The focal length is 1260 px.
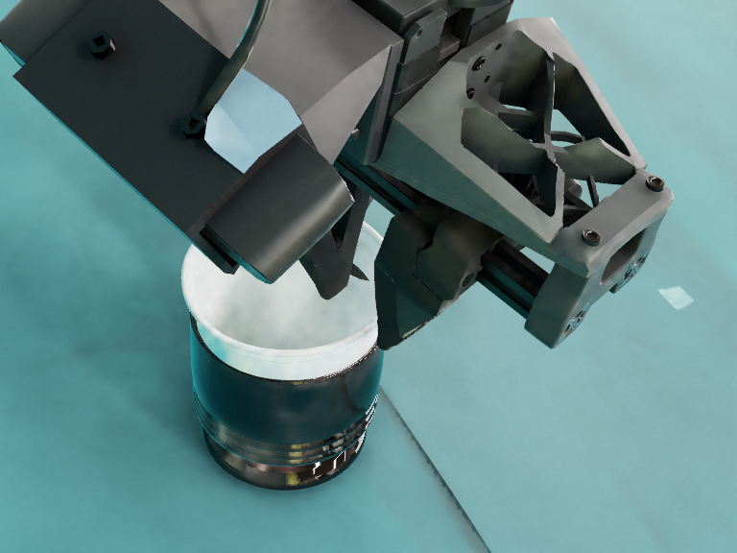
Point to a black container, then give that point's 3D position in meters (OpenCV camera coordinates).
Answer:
[278, 433], at (-0.033, 0.057, 0.459)

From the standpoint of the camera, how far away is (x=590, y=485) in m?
0.50

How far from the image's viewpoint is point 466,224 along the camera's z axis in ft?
1.13

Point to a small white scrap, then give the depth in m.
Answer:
(677,301), 0.583 m

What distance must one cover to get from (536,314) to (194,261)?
0.16m

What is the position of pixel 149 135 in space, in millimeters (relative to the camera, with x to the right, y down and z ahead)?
(-45, -29, 258)

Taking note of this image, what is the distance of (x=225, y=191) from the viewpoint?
0.25m

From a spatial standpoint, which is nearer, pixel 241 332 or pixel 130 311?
pixel 241 332

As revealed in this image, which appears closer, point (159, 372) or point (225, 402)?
point (225, 402)

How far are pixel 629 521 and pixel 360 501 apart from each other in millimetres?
105

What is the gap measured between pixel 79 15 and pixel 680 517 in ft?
1.07

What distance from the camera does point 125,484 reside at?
19.13 inches

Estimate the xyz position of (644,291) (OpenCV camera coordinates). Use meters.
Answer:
(0.128, 0.007, 0.587)

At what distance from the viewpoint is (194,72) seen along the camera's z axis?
260 mm

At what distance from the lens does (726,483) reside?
50.7 centimetres

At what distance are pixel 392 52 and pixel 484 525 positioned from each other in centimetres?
23.7

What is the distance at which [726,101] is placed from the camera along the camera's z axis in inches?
27.82

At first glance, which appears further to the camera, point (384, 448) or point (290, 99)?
point (384, 448)

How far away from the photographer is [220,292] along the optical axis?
1.593 feet
